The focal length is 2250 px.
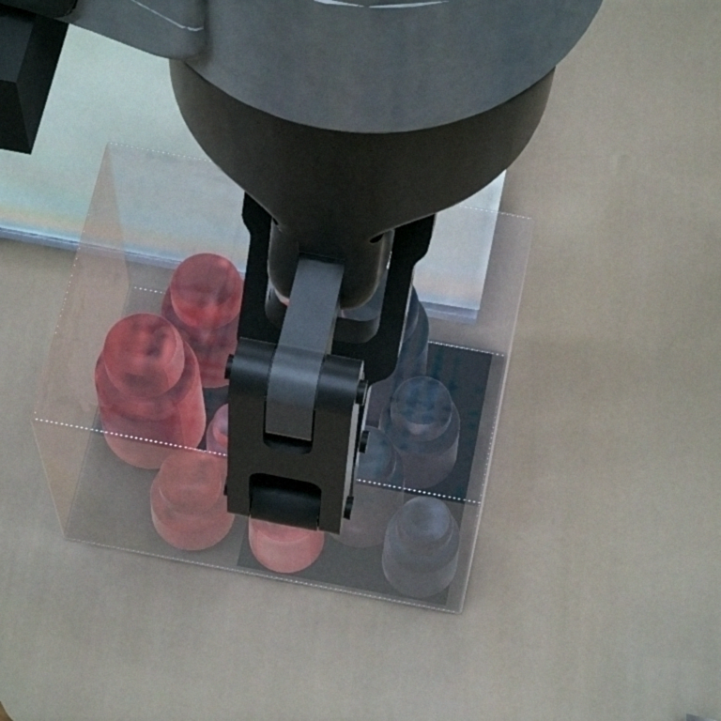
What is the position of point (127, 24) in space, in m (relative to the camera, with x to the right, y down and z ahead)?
(-0.039, -0.056, 0.375)

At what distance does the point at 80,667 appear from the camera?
60.2 cm

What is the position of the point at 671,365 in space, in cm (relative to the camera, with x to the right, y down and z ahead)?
(8.9, 0.1, 64.3)

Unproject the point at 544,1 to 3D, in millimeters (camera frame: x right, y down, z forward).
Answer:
(29, -57, 358)

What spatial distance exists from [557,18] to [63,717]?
0.296 metres

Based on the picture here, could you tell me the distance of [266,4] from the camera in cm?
34.9

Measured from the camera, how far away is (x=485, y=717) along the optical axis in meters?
0.599

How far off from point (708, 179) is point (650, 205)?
0.020m

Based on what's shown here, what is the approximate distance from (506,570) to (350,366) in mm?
203

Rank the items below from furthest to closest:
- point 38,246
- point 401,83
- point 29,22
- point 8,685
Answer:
1. point 38,246
2. point 8,685
3. point 29,22
4. point 401,83

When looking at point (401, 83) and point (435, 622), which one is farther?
point (435, 622)

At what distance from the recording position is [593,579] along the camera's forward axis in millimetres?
616

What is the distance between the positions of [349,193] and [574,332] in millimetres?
245

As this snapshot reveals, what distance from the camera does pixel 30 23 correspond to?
15.24 inches

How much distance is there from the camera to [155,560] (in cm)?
61.5

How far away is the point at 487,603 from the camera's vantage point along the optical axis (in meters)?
0.612

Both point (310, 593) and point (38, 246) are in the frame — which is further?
point (38, 246)

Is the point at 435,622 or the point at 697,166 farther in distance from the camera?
the point at 697,166

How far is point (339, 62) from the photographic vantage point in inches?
14.11

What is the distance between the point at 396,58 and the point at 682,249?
0.315 metres

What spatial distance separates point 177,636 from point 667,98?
0.222 metres

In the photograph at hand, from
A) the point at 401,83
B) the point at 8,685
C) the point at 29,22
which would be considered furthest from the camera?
the point at 8,685

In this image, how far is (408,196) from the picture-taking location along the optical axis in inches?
16.31
